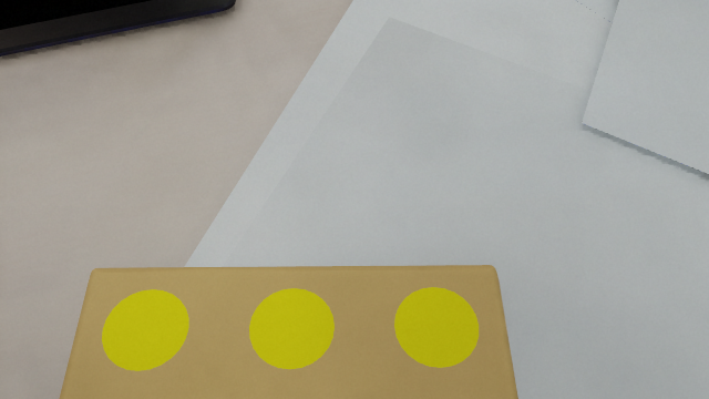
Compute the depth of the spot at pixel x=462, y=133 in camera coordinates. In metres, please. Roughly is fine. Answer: Around 0.21 m
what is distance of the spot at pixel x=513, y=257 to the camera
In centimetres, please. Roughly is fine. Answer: Around 19 cm
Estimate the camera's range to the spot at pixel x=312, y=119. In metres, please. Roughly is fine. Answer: Around 0.22 m
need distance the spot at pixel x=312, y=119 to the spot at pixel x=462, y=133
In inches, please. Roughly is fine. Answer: Around 2 in
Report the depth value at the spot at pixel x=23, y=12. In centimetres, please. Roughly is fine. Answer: Around 24 cm
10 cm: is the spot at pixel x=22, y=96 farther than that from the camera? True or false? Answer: True
